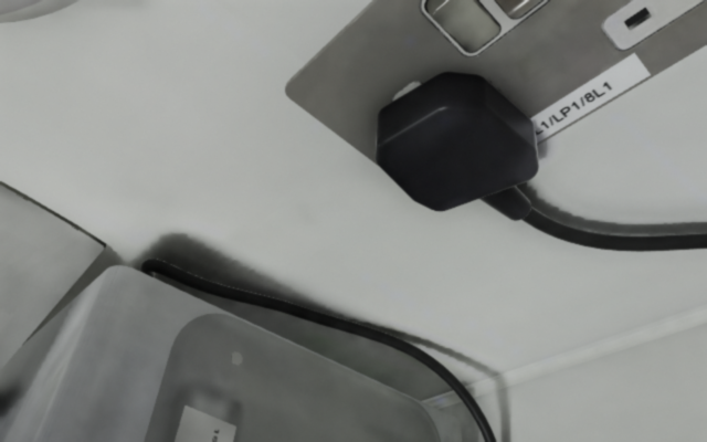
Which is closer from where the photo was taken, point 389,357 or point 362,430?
point 362,430

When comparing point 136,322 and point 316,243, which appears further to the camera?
point 316,243

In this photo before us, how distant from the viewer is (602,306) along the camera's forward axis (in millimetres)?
297

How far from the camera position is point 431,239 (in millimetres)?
259

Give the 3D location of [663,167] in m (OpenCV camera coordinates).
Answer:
(0.125, -0.022, 0.218)

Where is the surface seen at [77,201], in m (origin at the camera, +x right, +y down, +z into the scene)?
(-0.128, -0.009, 0.251)

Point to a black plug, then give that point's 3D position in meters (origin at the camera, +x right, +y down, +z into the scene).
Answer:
(453, 135), at (0.034, -0.029, 0.184)

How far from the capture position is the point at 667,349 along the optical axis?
0.979 feet

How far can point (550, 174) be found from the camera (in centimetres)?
22.4

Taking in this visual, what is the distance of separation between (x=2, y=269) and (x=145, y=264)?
0.06 meters

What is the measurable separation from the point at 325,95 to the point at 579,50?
8.7cm

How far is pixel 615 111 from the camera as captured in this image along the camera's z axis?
0.20m

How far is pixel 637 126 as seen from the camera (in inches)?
8.00

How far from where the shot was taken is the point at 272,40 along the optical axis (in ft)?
0.60

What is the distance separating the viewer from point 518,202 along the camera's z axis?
0.706 feet

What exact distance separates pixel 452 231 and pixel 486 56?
0.309 ft

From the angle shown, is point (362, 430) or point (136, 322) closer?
point (136, 322)

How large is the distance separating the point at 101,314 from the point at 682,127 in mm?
237
